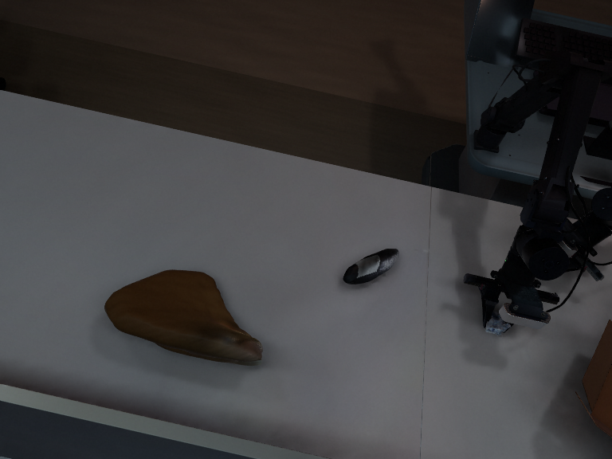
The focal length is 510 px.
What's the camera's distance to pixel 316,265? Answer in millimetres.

983

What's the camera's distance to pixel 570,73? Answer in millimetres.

838

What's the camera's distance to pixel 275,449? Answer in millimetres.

456

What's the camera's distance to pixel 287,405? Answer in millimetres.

820

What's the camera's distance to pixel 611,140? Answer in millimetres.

1252

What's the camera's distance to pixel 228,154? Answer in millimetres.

1122

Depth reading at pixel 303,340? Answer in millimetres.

888

